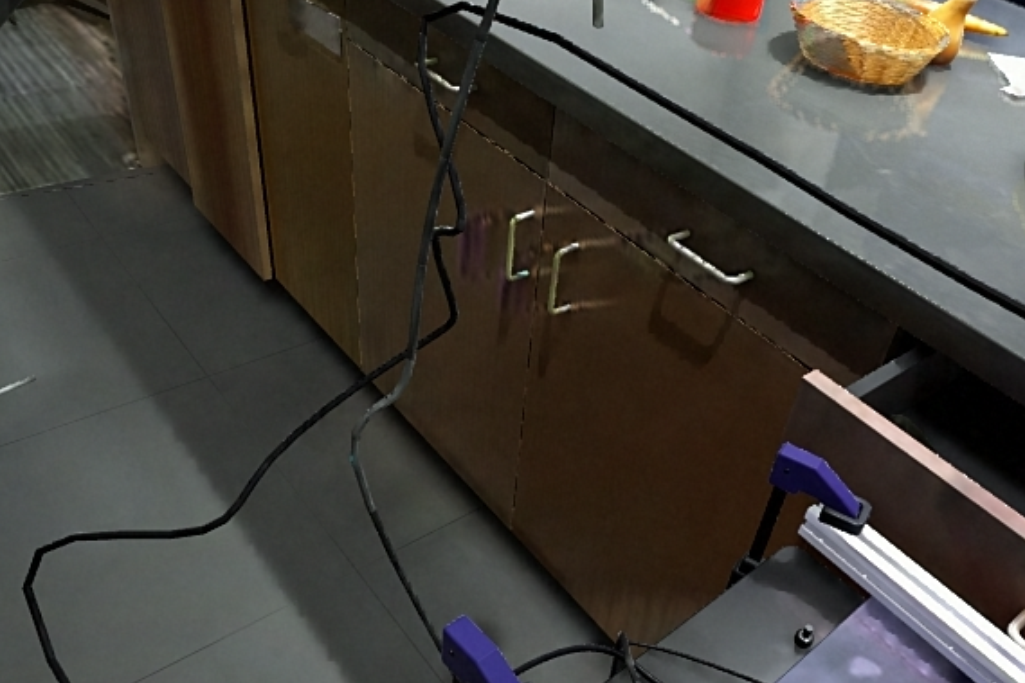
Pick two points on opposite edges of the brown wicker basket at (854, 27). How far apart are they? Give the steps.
Physical span ~ 18.6 cm
Opposite edges: (792, 19), (936, 55)
Apparent span = sqrt((936 - 792)**2 + (55 - 19)**2) = 148 px
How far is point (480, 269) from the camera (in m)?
1.38
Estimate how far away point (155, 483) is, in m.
1.67
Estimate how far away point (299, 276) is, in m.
1.94
